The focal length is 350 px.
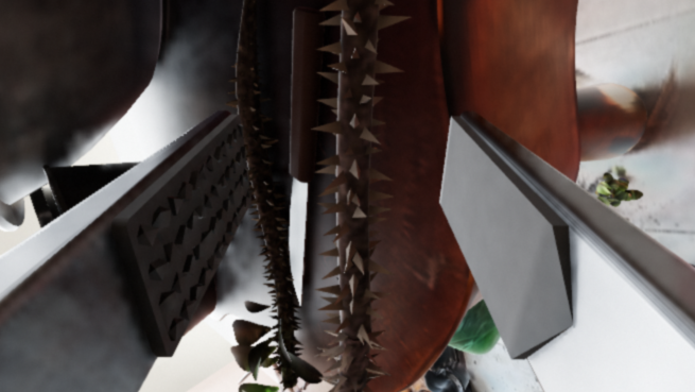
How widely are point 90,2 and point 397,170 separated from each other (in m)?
0.236

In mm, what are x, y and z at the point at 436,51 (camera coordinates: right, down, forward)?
(34, -56, 135)

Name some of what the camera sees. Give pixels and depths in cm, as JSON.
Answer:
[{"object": "knife", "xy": [302, 112], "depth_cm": 19.2}, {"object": "thorny branch", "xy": [264, 203], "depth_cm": 25.4}]

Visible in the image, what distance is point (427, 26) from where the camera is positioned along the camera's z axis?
134mm

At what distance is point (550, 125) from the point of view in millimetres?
202

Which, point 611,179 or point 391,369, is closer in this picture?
point 391,369

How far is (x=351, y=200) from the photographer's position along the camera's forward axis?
0.126 metres

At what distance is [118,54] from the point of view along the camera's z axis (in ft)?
0.913

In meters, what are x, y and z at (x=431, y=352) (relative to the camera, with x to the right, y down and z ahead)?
(0.046, 0.085, 0.197)

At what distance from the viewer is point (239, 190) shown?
0.085 meters

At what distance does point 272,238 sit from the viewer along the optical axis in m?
0.265

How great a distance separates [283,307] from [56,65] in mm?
237

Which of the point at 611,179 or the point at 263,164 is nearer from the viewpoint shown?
the point at 263,164

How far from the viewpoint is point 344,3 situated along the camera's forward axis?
0.100 meters

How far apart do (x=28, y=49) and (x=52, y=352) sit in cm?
26.1

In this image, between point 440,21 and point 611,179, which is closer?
point 440,21

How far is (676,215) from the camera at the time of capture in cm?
73.7

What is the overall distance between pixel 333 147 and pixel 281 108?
0.052 metres
